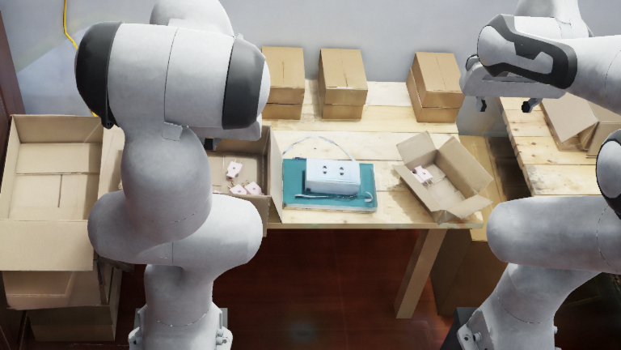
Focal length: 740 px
Of the two, pixel x=565, y=2 and the teal rectangular slab near x=293, y=165, which one is farther back?
the teal rectangular slab near x=293, y=165
Of the two, pixel x=262, y=289 and the closed cardboard box near x=348, y=74, which one is farther back?
pixel x=262, y=289
Of the two, the small open cardboard box near x=454, y=164 and pixel x=497, y=70, which one is farther back?
the small open cardboard box near x=454, y=164
Of the two, the carton near x=445, y=83 and pixel x=534, y=63, which one is farther back?
the carton near x=445, y=83
